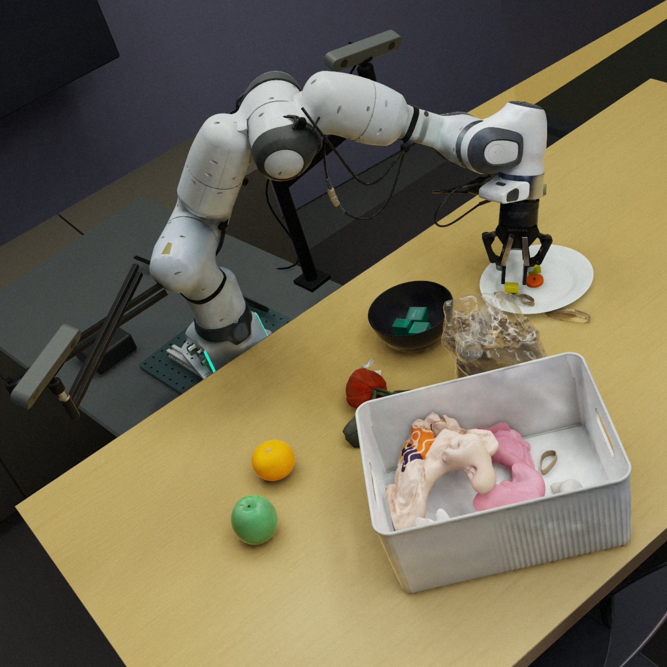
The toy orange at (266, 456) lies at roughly 6 feet from the camera.
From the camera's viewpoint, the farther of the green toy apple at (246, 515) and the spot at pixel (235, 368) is the spot at pixel (235, 368).
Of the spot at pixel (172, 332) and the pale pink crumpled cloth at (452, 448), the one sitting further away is the spot at pixel (172, 332).
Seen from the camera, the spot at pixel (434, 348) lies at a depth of 7 feet.
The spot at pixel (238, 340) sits 7 feet from the camera.
